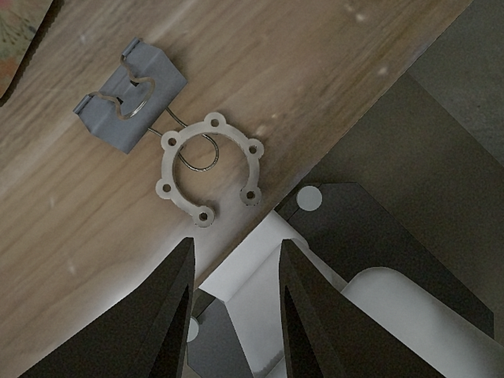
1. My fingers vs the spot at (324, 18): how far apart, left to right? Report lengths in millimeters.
Right by 48 mm.
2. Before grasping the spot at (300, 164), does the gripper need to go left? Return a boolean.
False
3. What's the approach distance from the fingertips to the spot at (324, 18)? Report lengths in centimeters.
12.2 cm.
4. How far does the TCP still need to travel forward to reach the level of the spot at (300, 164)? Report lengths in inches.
3.1 in.
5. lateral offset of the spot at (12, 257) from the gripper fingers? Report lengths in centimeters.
Left by 12.1 cm.
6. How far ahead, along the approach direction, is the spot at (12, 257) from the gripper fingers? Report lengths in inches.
1.9 in.
